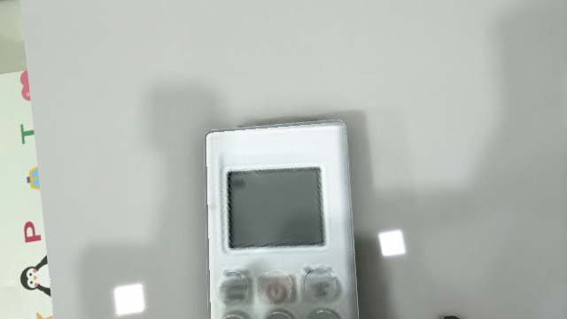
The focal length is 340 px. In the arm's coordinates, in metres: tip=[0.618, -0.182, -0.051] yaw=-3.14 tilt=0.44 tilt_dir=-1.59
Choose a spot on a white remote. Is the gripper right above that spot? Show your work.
White remote: at (302, 201)
Where the gripper would land: (312, 312)
Error right in the picture ≈ -0.002 m
Error up in the picture ≈ 0.037 m
Picture right, in the arm's axes = (cos(yaw), sin(yaw)) = (cos(-3.14), sin(-3.14)) = (-1.000, -0.002)
Picture up, in the arm's axes = (-sin(yaw), cos(yaw)) = (0.002, -1.000)
Move = error right × picture right + error up × picture up = -0.002 × (-1.000, -0.002) + 0.037 × (0.002, -1.000) = (0.002, -0.037) m
New position = tip + move = (0.618, -0.182) + (0.002, -0.037) = (0.620, -0.219) m
Length of the move = √(0.002² + (-0.037)²) = 0.037 m
Lined up (within 0.02 m)? 0.037 ≥ 0.02, so no
